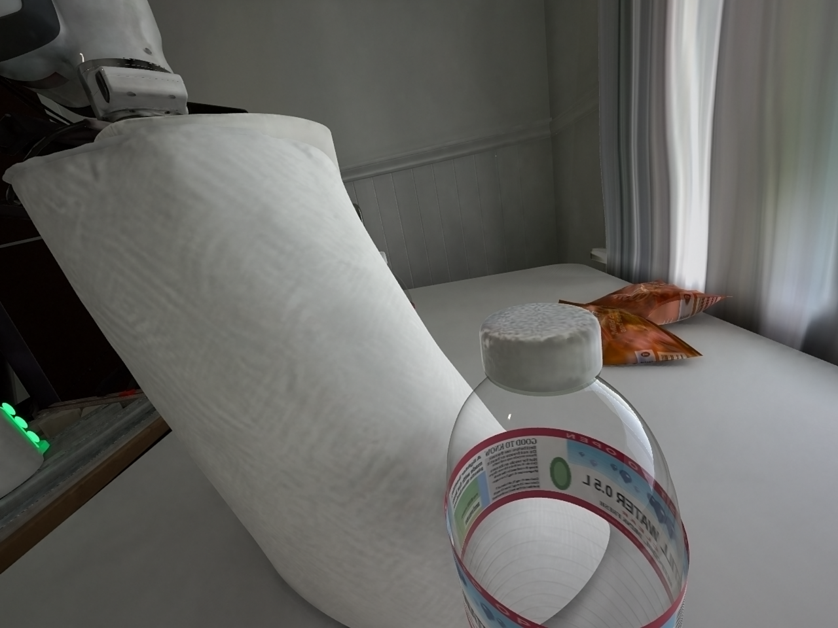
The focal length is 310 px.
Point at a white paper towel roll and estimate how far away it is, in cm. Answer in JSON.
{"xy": [319, 479], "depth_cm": 14.0}
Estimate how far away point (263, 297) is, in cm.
13.5
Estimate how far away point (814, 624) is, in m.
0.154
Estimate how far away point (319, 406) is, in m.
0.136
